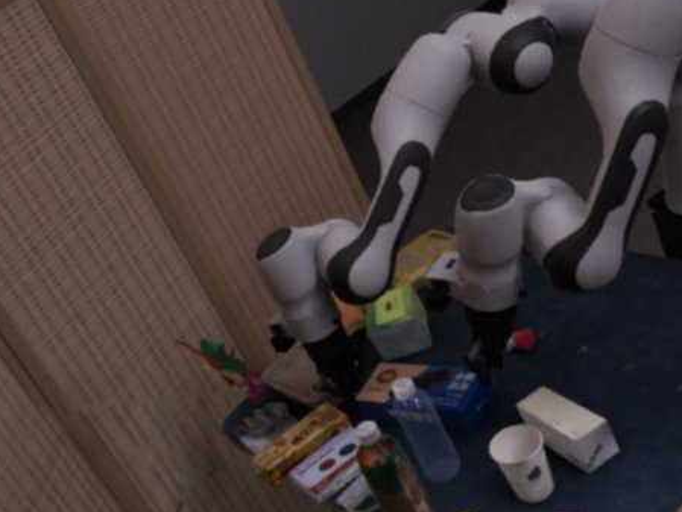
> Find the true width of the white paper cup near x=524, y=473. I need it in meters.
0.06 meters
> Please determine how far apart the white paper cup near x=524, y=473 and the tissue box near x=388, y=324 are. I need it in meters.
0.48 meters
> Given the white box near x=591, y=442 and the tissue box near x=388, y=324, return the one farther from the camera.
the tissue box
> Give the true size of the white paper cup near x=524, y=473 along its longest axis. I need it in meters.
0.10 meters
> Which is farther from the spot the photo was taken from, the white paper cup near x=524, y=473 or the yellow snack package near x=309, y=430?
the yellow snack package
